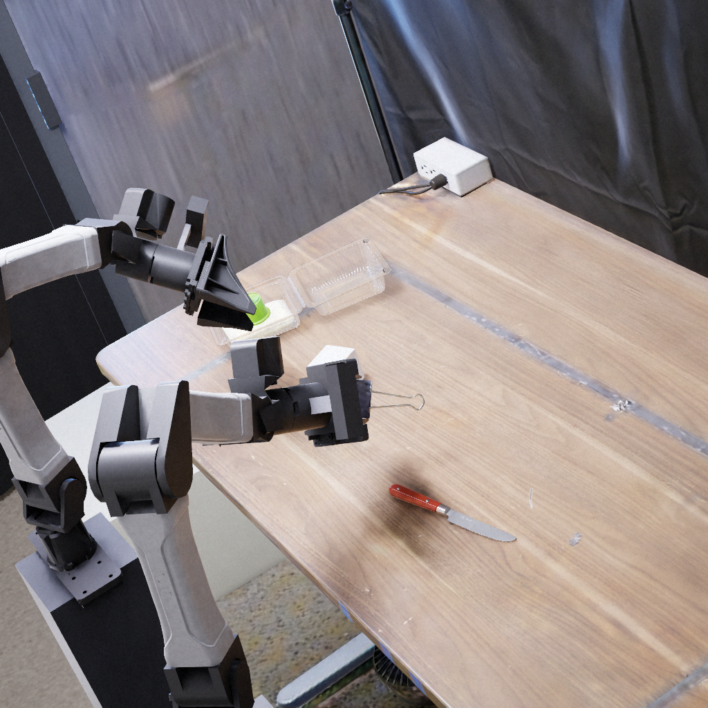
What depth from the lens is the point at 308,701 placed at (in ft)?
9.884

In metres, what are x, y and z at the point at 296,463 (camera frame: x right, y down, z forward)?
(-0.080, 0.153, 2.203)

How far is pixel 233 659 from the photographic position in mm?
1723

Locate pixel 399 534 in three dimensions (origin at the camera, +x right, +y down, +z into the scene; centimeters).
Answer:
(5.8, 23.1, 201.6)

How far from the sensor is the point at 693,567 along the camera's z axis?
1.815 m

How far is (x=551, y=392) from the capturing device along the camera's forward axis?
216.5cm

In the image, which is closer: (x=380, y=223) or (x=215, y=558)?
(x=380, y=223)

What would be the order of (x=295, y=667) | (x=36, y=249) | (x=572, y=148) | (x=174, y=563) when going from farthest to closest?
(x=295, y=667) > (x=572, y=148) > (x=36, y=249) > (x=174, y=563)

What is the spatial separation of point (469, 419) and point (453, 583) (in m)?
0.321

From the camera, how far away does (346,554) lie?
79.27 inches

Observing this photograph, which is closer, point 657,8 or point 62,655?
point 657,8

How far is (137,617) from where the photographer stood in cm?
217.4

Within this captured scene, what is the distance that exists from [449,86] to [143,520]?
1.257 m

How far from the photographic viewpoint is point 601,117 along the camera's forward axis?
7.647ft

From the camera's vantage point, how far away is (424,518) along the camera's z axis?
2.026 metres

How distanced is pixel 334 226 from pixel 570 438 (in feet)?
2.639

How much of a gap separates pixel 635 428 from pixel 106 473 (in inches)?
29.91
